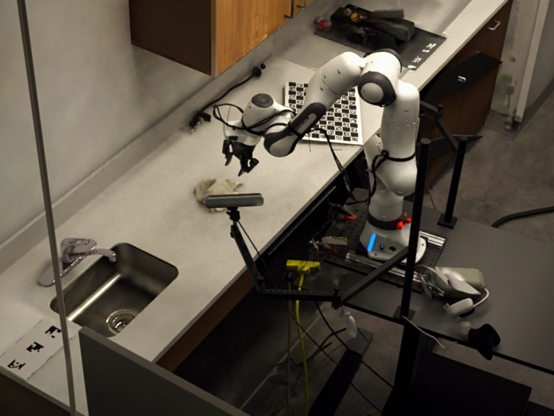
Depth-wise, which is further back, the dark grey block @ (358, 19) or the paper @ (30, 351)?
Farther: the dark grey block
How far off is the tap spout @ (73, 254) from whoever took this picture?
It's about 3.4 m away.
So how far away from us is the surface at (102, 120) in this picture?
Maybe 3.6 m.
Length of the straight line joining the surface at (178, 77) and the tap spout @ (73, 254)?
Close to 0.9 m.
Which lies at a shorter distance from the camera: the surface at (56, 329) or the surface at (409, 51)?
The surface at (56, 329) is the nearer one.
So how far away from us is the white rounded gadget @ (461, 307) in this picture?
About 3.3 m from the camera.
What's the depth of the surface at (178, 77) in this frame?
It's roughly 3.9 m from the lens.
